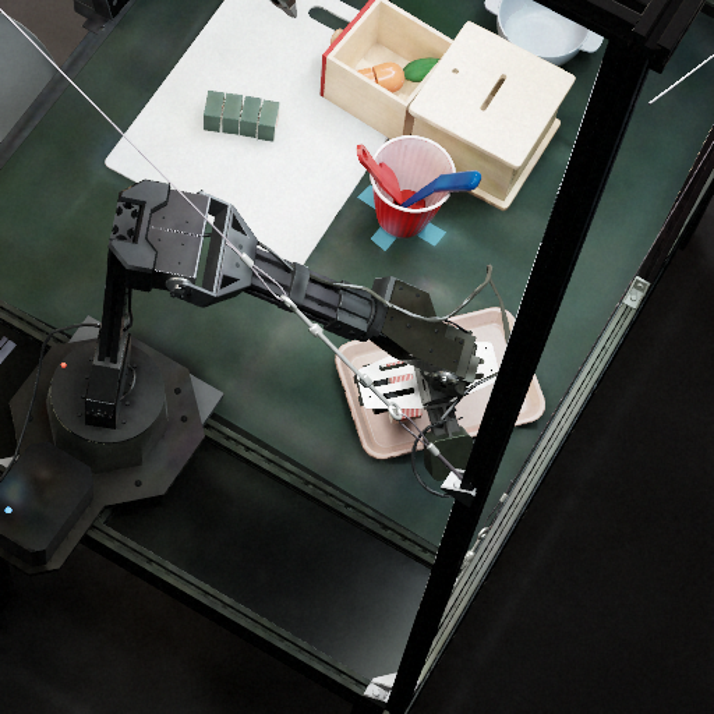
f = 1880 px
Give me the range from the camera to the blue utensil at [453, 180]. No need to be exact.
2.1 meters
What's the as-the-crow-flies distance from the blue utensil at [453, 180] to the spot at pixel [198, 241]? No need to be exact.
0.5 meters
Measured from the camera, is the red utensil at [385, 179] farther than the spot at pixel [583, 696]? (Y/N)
N
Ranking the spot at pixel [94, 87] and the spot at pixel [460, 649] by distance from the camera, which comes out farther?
the spot at pixel [460, 649]
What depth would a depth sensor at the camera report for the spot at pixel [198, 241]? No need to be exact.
1.7 meters
